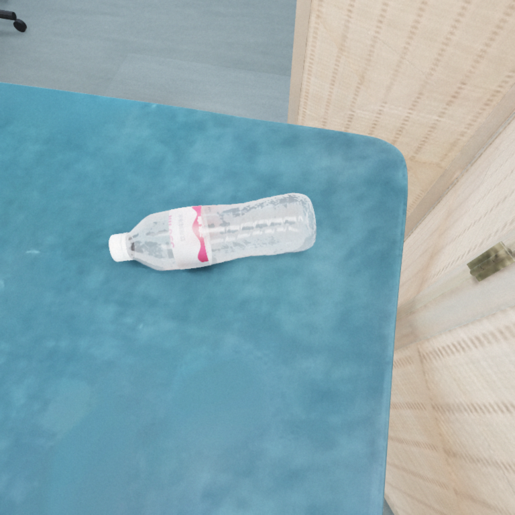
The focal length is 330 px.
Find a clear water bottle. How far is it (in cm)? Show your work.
Location: (272, 222)
Opposite edges: (126, 246), (315, 219)
Size in the image = sqrt((315 - 126)**2 + (246 - 219)**2) = 191 px
Actual size ~ 20.1 cm
Distance from the camera = focal length * actual size / size in the image = 330 * 20.1 / 191 = 34.7 cm
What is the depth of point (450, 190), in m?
0.79
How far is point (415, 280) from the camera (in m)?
0.49
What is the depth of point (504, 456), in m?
0.35
